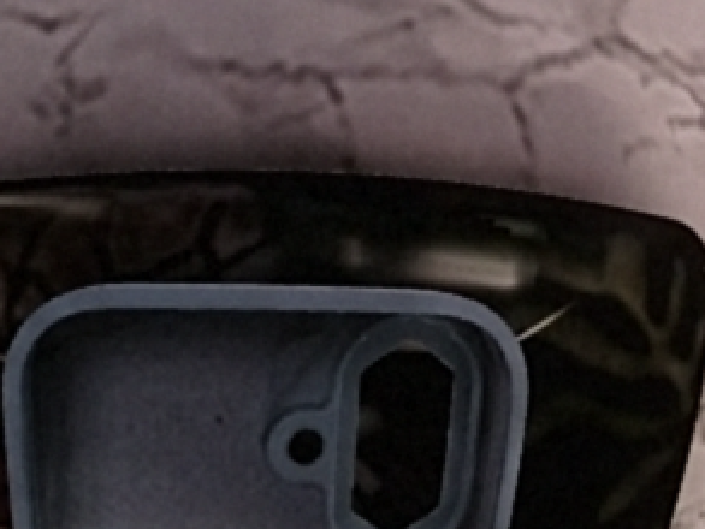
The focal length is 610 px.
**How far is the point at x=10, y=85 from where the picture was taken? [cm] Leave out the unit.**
10.8

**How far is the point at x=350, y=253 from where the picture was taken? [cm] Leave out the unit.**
10.7

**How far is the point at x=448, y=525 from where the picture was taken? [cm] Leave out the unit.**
9.7

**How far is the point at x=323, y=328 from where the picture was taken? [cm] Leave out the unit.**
9.0

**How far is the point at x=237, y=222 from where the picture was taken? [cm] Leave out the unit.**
10.0

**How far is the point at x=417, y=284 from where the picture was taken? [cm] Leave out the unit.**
11.3

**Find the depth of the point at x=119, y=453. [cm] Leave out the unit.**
8.4

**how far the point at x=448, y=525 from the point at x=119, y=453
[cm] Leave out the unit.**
5.6

